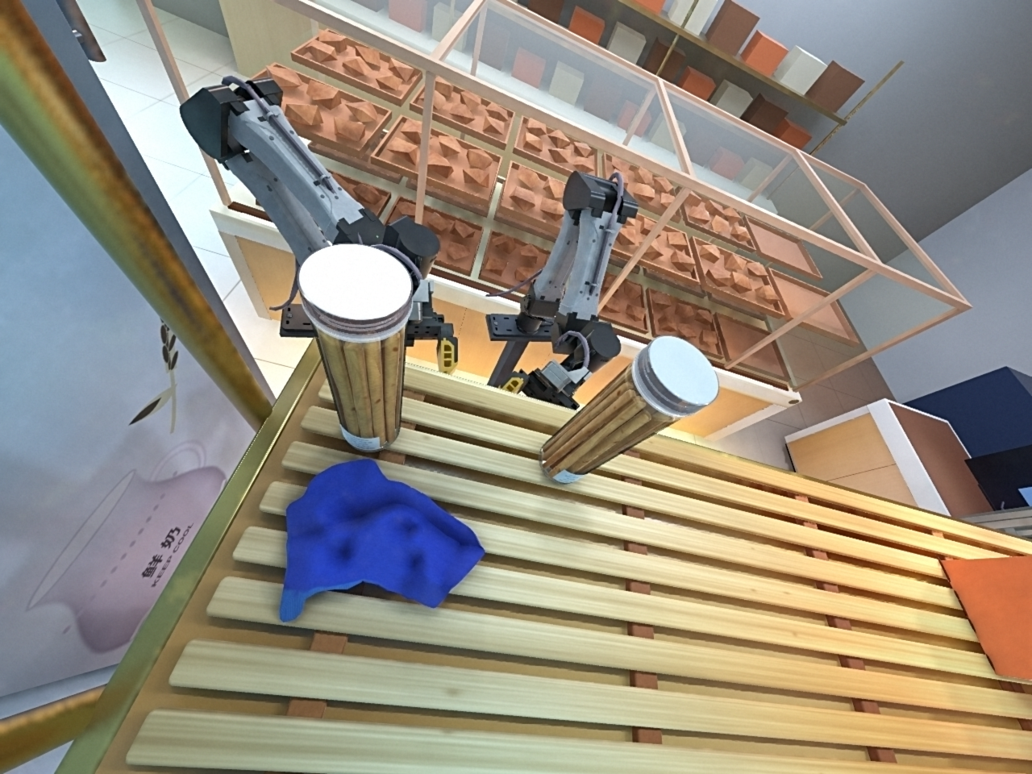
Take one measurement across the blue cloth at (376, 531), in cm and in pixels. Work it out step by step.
Actual size ≈ 10.2 cm
Edges: (370, 459), (382, 587)
Apparent size = sqrt((382 - 370)^2 + (587 - 459)^2) = 129 px
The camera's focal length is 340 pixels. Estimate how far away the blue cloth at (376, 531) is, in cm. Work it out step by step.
Distance from the camera = focal length * actual size / apparent size = 340 * 10.2 / 129 = 26.9 cm
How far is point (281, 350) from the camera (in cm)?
177.9
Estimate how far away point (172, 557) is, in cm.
69.9
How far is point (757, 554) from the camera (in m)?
0.413
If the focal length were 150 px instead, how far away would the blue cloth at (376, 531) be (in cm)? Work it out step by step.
Distance from the camera = focal length * actual size / apparent size = 150 * 10.2 / 129 = 11.9 cm
